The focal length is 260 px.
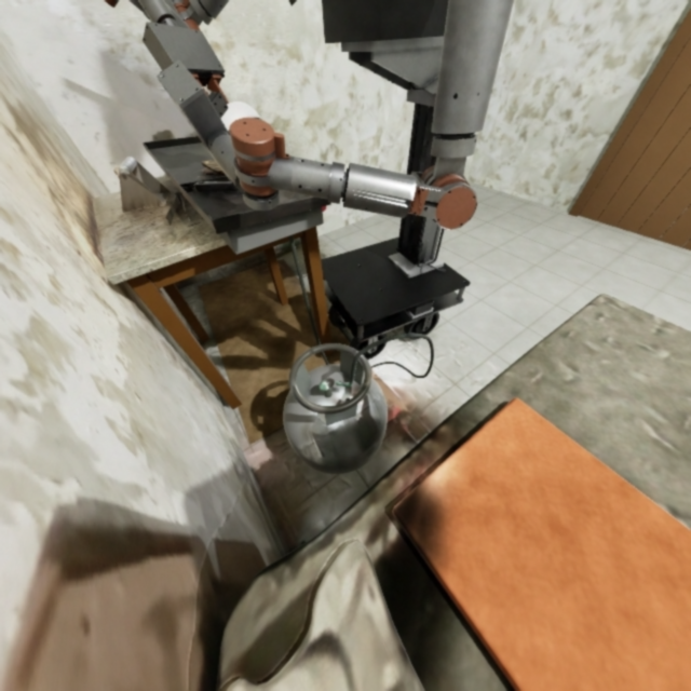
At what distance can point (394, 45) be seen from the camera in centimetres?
56.7

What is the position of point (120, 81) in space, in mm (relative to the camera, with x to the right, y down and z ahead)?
(-977, -1146, 1121)

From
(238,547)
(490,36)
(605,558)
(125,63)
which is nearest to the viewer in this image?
(605,558)

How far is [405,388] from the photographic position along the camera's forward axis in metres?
1.192

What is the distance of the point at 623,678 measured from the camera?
16.7 cm

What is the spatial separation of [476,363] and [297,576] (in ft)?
4.113

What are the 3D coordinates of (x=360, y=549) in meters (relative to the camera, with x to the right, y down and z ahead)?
(0.012, 0.171, 0.217)

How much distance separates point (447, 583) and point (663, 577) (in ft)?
0.537

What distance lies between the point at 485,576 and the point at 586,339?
34.3 centimetres

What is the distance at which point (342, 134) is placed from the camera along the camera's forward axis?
177.8 centimetres

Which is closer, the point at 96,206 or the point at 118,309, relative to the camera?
the point at 118,309

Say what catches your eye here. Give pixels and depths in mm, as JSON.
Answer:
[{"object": "metal burger press", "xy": [140, 185], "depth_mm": 778}, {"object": "grey gas cylinder", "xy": [357, 420], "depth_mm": 762}]

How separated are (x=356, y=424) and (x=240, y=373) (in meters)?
0.774

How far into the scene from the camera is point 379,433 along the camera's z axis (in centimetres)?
79.9

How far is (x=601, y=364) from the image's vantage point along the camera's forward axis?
1.113 ft

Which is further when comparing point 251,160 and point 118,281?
point 118,281

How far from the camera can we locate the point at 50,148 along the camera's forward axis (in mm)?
755

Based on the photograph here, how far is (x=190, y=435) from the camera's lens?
57.7 cm
